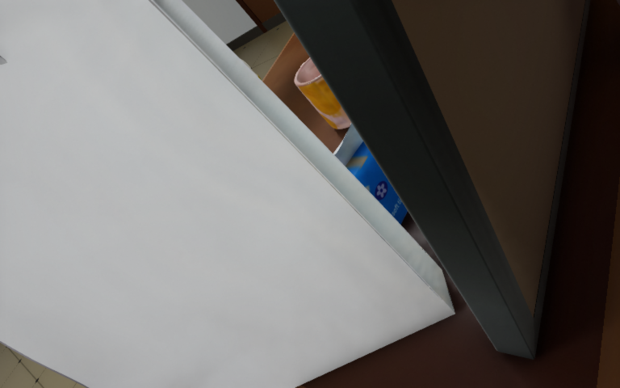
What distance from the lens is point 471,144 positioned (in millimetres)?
199

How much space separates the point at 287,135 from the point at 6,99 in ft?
0.535

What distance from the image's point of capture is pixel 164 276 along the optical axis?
326 mm

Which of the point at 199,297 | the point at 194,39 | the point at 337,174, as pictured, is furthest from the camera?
the point at 199,297

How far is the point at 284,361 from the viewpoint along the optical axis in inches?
15.41

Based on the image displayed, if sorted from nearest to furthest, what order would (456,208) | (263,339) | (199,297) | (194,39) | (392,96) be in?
(392,96)
(456,208)
(194,39)
(199,297)
(263,339)

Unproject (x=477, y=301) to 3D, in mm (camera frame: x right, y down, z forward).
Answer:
(98, 63, 255)

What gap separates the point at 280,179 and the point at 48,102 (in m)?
0.139

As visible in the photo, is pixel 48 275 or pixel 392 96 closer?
pixel 392 96

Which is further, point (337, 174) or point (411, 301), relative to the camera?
point (411, 301)

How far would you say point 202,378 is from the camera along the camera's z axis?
1.336 ft

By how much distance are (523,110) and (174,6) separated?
0.703 feet

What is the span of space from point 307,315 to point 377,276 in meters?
0.070

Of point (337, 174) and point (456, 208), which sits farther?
point (337, 174)

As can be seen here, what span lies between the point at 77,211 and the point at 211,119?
0.382ft

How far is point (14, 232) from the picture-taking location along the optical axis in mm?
303

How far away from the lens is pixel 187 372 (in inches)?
15.72

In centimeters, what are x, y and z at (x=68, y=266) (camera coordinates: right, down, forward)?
(-17.8, 5.3, 32.1)

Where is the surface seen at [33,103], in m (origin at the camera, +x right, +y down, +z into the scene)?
(-0.155, -0.051, 0.244)

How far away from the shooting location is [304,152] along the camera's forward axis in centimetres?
30.3

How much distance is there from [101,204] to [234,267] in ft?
0.330

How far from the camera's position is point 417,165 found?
0.172m

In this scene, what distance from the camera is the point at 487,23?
0.215 metres
